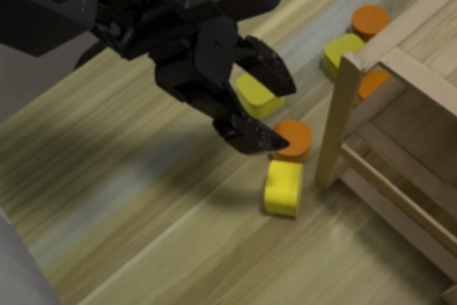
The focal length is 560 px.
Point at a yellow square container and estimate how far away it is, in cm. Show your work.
Position in the image: (274, 180)
Edge pixels: (275, 212), (281, 161)
Span in the image = √((281 − 275)² + (212 − 161)²) = 51 px
Real span ≈ 6.2 cm
Depth = focal length × real span / span in the image = 560 × 6.2 / 51 = 68.1 cm
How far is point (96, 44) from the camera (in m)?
1.499
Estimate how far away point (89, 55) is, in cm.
148.2
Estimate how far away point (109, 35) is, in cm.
45.2
